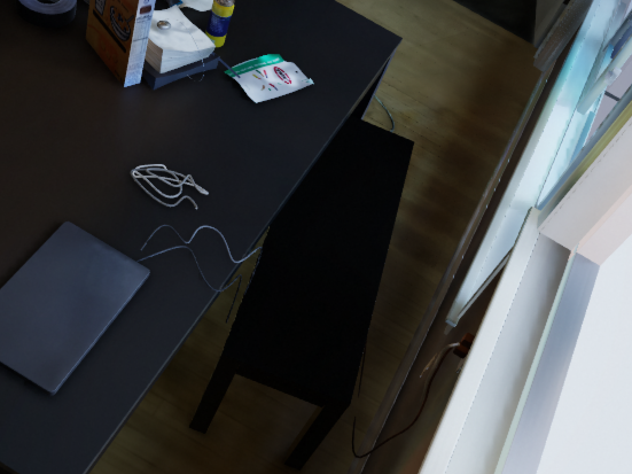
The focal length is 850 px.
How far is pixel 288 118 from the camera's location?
227.4cm

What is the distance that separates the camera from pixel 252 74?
2.319 meters

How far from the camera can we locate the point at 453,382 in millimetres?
1879

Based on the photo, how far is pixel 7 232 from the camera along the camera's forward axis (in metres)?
1.793

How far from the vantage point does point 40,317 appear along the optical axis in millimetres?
1675

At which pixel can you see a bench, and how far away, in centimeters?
(320, 354), 221.9 centimeters

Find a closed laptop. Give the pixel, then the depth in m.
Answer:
(61,295), 1.719 m

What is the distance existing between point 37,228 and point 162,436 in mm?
851

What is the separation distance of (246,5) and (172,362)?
109.3cm

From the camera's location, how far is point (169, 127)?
6.960 feet

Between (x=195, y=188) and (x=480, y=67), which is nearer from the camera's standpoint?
(x=195, y=188)

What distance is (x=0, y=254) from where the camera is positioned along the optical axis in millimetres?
1755

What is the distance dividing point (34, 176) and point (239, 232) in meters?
0.480

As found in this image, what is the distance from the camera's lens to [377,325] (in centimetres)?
289.7

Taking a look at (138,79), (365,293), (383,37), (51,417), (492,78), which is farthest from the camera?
(492,78)

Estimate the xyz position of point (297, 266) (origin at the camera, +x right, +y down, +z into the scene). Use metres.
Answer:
(-0.052, 0.084, 2.372)

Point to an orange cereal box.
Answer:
(121, 47)

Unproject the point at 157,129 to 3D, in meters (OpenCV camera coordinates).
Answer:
(-0.395, -0.269, 2.107)

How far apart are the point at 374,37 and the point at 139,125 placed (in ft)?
2.861

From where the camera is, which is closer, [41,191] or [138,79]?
[41,191]
